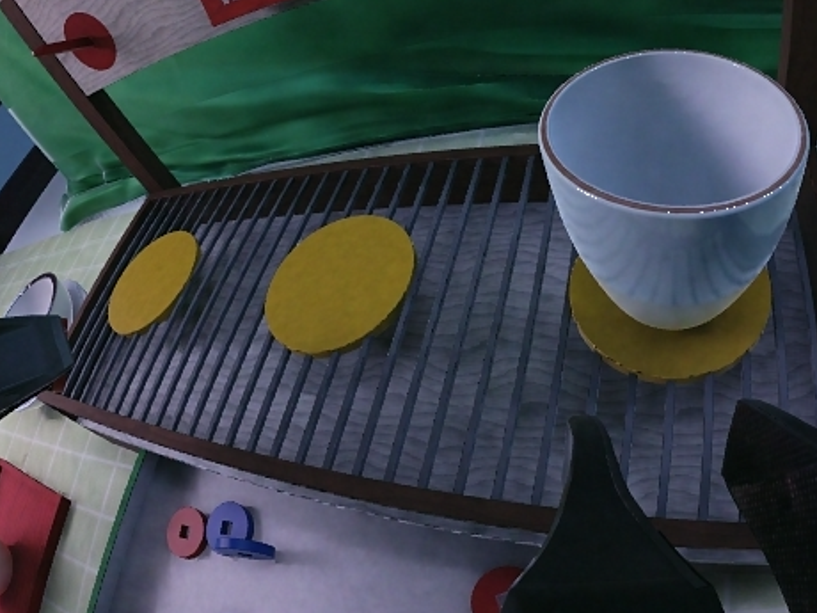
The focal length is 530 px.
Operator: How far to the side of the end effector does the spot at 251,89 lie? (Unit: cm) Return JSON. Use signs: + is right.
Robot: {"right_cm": -22.4}
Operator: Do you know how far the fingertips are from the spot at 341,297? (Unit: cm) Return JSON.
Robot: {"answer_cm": 15.2}
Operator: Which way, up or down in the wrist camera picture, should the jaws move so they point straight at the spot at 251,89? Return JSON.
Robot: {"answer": "up"}
